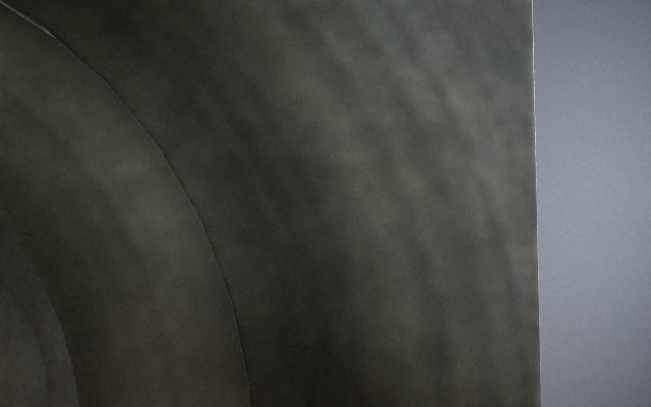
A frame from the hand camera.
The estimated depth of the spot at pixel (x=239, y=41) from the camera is 9 cm.
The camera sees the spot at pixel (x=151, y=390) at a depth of 9 cm.
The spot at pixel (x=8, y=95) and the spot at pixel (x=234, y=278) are 4 cm apart.
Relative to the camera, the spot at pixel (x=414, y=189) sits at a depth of 9 cm.
